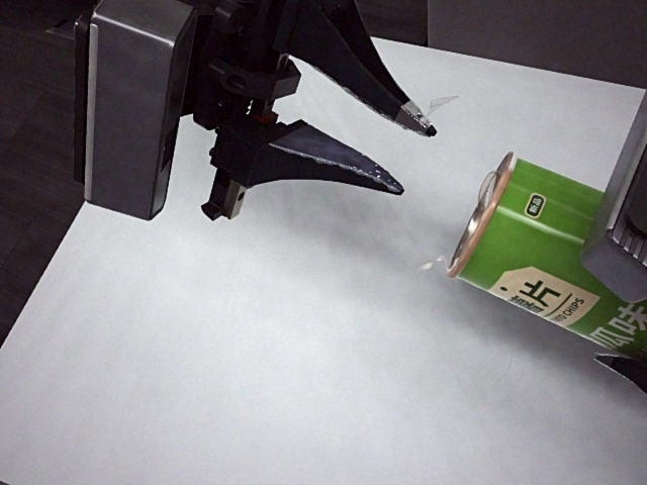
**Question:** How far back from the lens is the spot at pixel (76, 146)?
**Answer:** 14.3 centimeters

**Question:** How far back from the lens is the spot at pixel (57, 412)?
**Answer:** 34.0 centimeters

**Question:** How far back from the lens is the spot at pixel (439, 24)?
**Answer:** 65.0 centimeters

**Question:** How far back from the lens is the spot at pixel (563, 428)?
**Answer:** 26.8 centimeters

